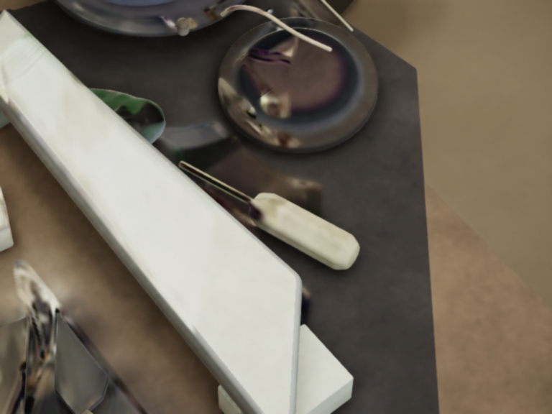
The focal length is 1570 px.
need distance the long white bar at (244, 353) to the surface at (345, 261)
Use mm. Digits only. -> 117
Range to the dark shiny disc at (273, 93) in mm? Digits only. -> 1124
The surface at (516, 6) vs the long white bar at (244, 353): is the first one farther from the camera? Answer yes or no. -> yes
